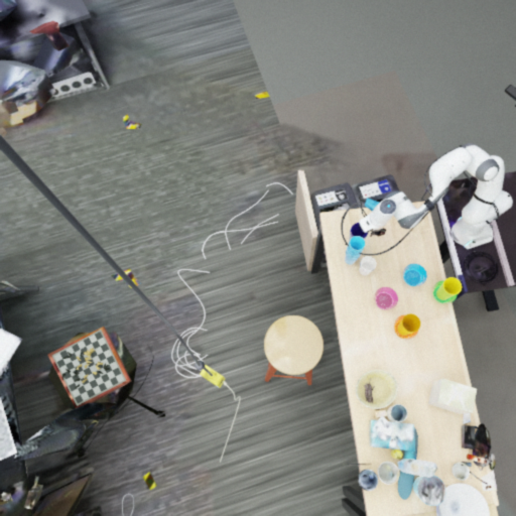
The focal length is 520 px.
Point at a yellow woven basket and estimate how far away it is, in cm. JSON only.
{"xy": [387, 384], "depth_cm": 250.0}
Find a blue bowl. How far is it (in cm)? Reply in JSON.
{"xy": [414, 276], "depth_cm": 268.5}
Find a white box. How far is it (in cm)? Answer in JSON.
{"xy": [464, 401], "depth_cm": 233.0}
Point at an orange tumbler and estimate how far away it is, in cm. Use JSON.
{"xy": [411, 320], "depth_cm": 254.3}
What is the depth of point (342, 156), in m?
3.998
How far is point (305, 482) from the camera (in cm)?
326.0
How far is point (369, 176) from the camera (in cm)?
393.7
